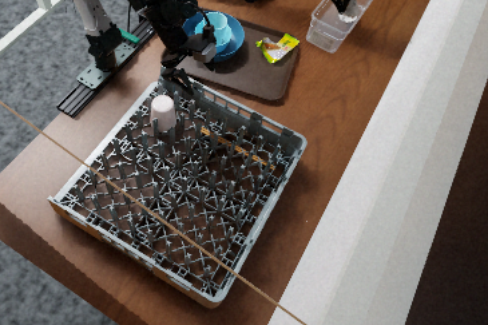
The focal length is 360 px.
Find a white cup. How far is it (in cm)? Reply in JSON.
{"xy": [167, 109], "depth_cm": 96.8}
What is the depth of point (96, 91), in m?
1.098
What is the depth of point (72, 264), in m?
0.882
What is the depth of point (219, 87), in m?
1.142
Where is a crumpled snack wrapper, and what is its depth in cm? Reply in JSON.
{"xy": [280, 48], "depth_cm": 121.1}
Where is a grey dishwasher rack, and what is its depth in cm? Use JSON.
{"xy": [282, 139], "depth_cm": 101.6}
